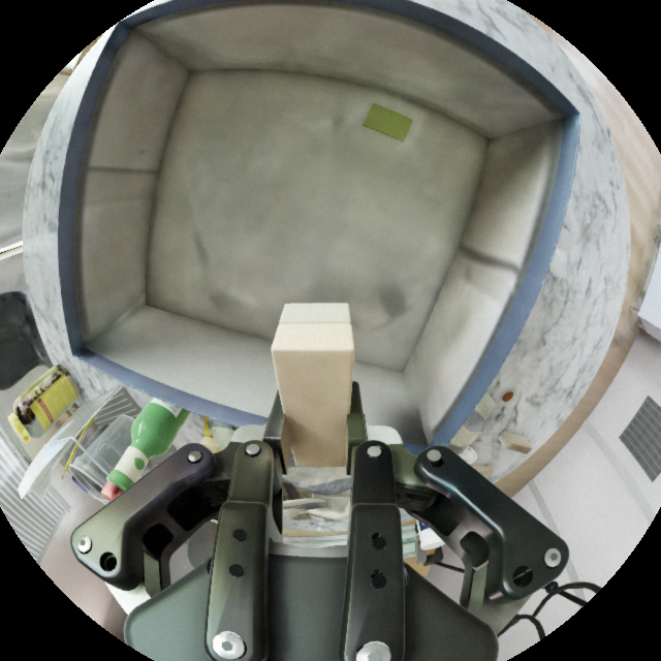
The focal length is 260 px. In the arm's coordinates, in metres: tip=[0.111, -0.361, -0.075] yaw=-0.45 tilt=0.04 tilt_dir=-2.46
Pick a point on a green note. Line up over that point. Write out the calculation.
Green note: pixel (377, 117)
Spot straight below the gripper: (320, 388)
Offset right in the picture ≈ 0.043 m
Offset up in the picture ≈ 0.172 m
Picture right, in the arm's axes = (cos(yaw), sin(yaw)) = (cos(-0.45), sin(-0.45)) = (0.900, -0.435)
Picture up, in the arm's axes = (-sin(yaw), cos(yaw)) = (0.435, 0.900)
Move = offset right × picture right + offset up × picture up = 0.043 × (0.900, -0.435) + 0.172 × (0.435, 0.900) = (0.114, 0.136) m
New position = tip + move = (0.111, -0.361) + (0.114, 0.136) = (0.225, -0.225) m
Length of the move = √(0.114² + 0.136²) = 0.177 m
Already lined up (within 0.02 m)? 0.177 ≥ 0.02, so no
